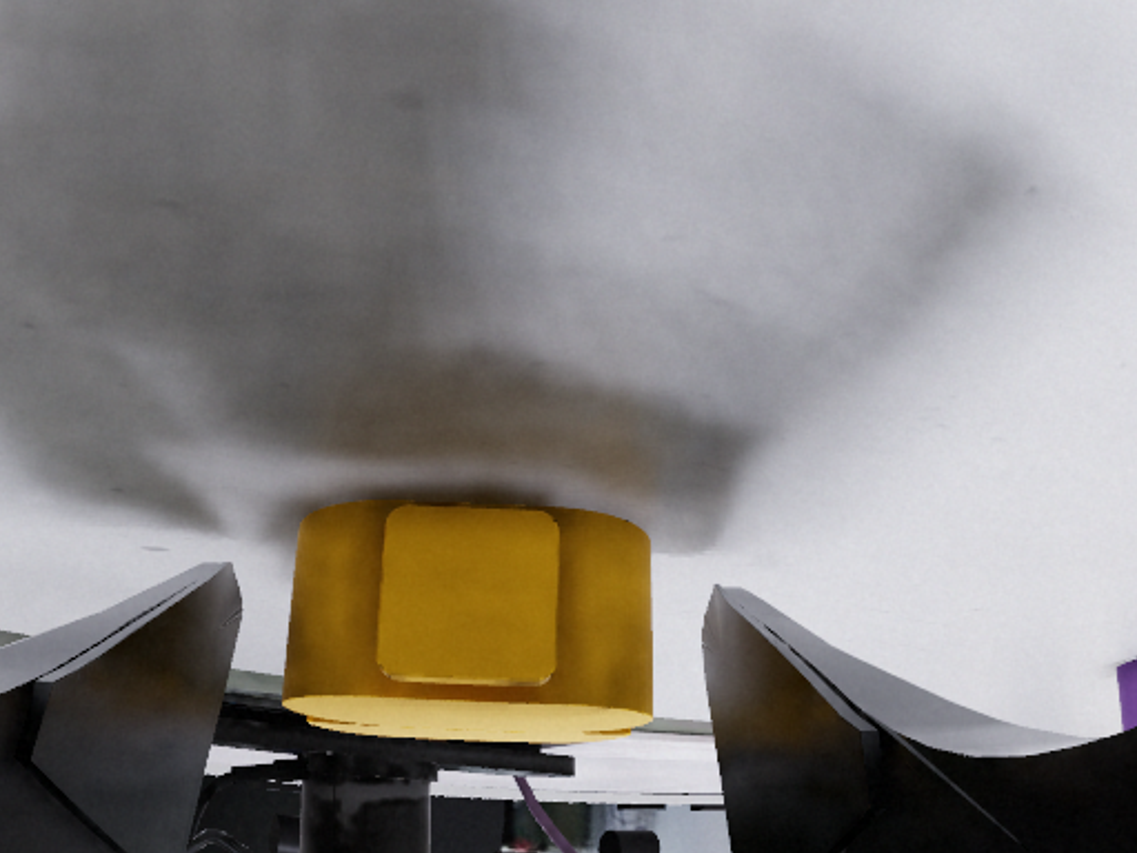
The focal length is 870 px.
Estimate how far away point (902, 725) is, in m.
0.081
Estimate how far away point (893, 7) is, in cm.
4.8
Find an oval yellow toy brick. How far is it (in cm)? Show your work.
Position in the image: (574, 649)
Endpoints: (291, 609), (652, 623)
Size in the image = √((652 − 291)² + (623 − 609)²) = 361 px
Physical size ≈ 5.9 cm
Distance = focal length × physical size ÷ size in the image = 870 × 5.9 ÷ 361 = 14.2 cm
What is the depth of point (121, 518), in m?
0.151
